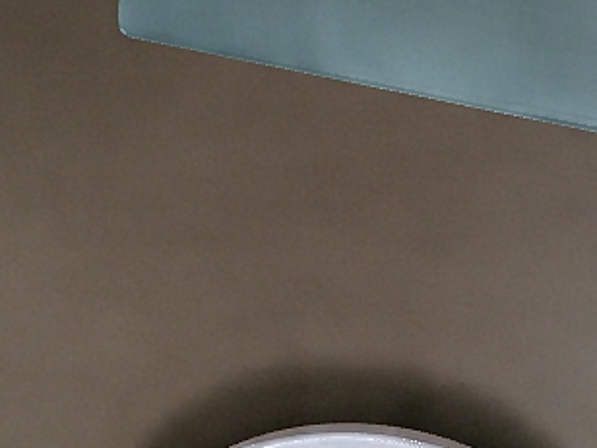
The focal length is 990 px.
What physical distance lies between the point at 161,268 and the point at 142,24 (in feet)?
0.692

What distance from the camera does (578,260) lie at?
0.953 feet

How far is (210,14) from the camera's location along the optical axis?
0.111 metres

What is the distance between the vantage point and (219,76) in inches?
11.28

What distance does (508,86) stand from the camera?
108 millimetres

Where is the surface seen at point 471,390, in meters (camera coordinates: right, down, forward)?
(0.057, 0.055, 0.318)

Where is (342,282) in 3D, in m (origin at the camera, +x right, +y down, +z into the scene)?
(0.014, 0.018, 0.309)

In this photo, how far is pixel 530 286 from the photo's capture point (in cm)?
29.7

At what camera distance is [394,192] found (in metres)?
0.292

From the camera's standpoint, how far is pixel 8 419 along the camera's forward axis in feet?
1.178

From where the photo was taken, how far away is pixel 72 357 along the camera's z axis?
1.120 feet

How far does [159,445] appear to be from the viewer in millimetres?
352

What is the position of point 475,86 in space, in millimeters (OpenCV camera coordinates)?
(20, -15, 108)

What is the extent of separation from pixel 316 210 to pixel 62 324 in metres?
0.099

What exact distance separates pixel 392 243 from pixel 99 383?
0.117m
